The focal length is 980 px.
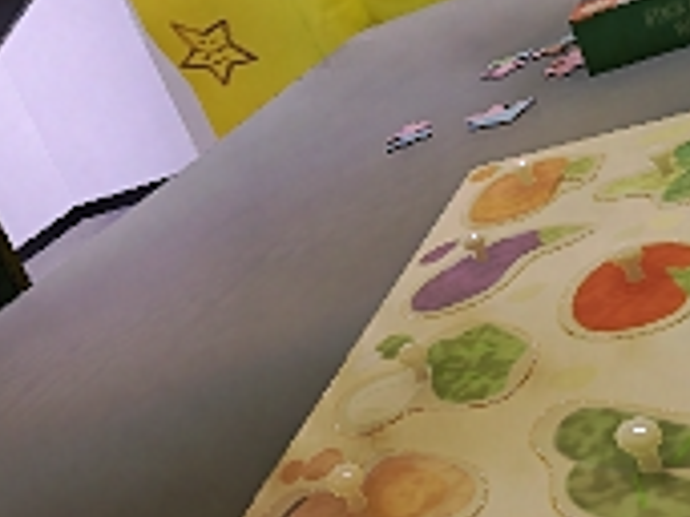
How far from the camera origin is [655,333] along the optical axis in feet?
0.988

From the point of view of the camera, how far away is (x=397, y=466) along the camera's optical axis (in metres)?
0.291

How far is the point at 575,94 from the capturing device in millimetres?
576

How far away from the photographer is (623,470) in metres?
0.252

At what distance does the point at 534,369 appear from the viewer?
310mm

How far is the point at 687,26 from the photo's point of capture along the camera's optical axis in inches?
22.15

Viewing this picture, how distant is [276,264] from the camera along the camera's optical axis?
1.710 ft

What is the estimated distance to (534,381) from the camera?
304 mm

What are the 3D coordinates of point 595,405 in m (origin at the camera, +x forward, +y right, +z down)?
(0.280, 0.066, 0.038)

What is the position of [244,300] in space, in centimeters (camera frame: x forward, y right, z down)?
(49.1, -5.2, 2.0)

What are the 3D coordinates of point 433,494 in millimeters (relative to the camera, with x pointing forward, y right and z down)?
(273, 22, 61)

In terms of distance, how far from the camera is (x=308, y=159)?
704mm
